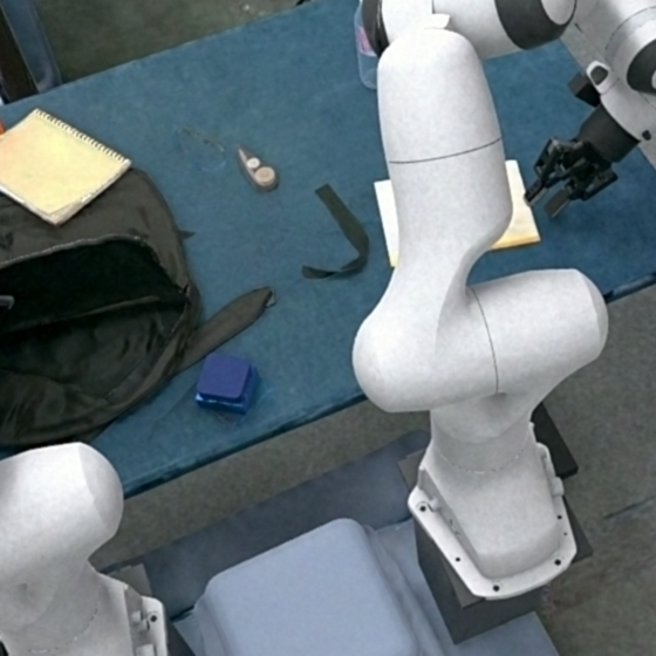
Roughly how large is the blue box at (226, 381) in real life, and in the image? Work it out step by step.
Actual span ≈ 7.2 cm
Edges: (222, 411), (231, 356)
Apparent span = √((231 - 222)² + (411 - 356)²) = 56 px
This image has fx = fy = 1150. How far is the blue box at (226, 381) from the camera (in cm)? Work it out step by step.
Distance = focal length × actual span / apparent span = 1150 × 7.2 / 56 = 147.9 cm
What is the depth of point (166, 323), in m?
1.56
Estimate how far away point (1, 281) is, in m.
1.44
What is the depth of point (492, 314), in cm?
109.6
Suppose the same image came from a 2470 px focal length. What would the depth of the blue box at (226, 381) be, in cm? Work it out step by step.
Distance = focal length × actual span / apparent span = 2470 × 7.2 / 56 = 317.6 cm
